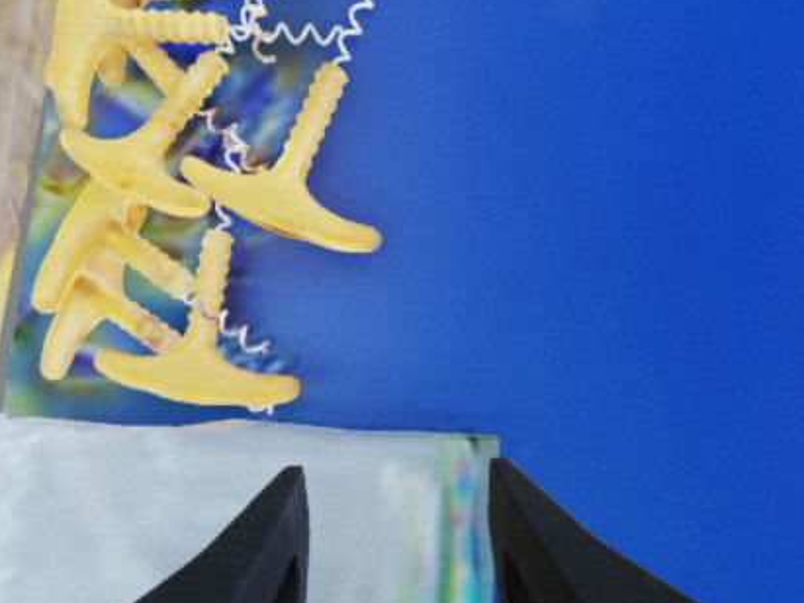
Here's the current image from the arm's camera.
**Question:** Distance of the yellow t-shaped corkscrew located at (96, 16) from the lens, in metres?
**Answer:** About 0.239 meters

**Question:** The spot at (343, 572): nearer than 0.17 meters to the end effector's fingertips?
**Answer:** Yes

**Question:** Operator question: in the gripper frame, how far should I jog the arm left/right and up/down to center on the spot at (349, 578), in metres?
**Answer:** 0.014 meters left; 0.096 meters down

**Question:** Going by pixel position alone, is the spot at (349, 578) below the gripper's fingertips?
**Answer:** Yes

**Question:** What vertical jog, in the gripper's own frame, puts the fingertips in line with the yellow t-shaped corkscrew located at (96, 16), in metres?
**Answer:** 0.069 meters up

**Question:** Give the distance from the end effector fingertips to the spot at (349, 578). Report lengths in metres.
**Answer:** About 0.118 meters

